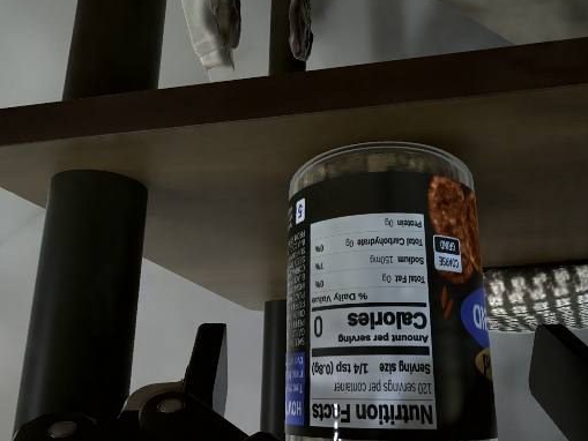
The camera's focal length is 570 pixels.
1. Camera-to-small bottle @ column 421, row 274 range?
129 millimetres
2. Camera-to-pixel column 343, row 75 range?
132 millimetres
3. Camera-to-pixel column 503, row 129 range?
138 millimetres
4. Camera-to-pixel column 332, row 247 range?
136 millimetres
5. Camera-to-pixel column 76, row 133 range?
145 millimetres
